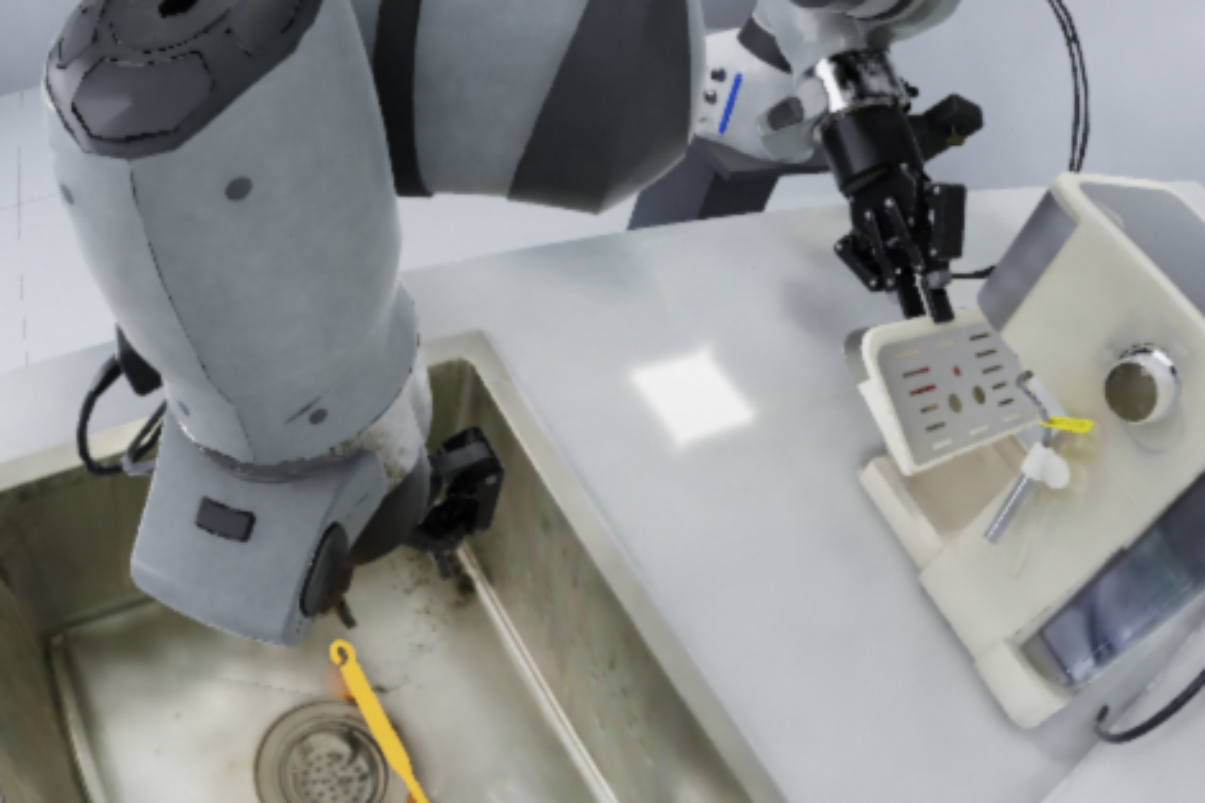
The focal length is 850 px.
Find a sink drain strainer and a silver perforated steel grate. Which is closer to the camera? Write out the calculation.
Sink drain strainer: at (318, 786), depth: about 55.1 cm
Silver perforated steel grate: at (945, 359), depth: about 62.2 cm
Depths: 55.1 < 62.2
Closer: sink drain strainer
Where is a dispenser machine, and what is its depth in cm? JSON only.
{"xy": [1152, 584], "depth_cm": 42.9}
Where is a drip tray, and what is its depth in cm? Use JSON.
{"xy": [855, 356], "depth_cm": 59.0}
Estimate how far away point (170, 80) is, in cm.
13.6
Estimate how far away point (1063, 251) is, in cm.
43.0
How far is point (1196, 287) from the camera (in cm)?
40.2
